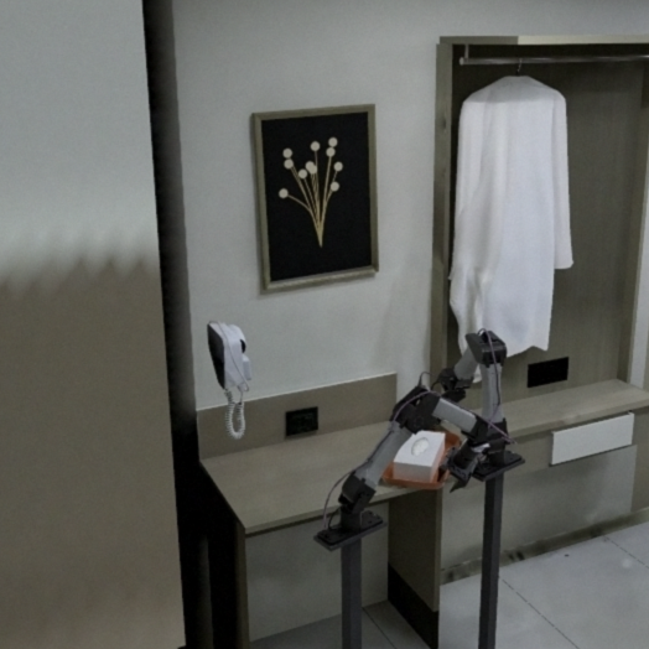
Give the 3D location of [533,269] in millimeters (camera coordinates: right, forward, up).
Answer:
(766, 3202, 202)

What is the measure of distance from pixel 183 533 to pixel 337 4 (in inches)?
72.61

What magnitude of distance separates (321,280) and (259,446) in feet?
2.042

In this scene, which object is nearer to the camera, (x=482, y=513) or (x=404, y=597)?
(x=404, y=597)

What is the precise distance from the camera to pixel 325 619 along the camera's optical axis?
135.25 inches

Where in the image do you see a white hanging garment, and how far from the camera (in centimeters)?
[510,261], 315.4 centimeters

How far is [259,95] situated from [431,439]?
1.268 metres

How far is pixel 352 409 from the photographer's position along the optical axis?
3204 mm

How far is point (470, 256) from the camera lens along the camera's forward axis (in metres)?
3.056

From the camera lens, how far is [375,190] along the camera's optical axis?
2.982 meters

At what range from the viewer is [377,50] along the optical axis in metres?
2.859

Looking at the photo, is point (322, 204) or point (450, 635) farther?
point (450, 635)

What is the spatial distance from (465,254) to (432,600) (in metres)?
1.248

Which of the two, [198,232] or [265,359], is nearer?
[198,232]

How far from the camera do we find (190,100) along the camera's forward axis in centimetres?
265.3

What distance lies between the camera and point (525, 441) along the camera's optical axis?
10.906 ft

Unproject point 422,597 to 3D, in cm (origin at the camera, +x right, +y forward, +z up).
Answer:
(36.3, 325.8, -100.5)

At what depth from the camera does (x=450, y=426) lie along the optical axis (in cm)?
330.1
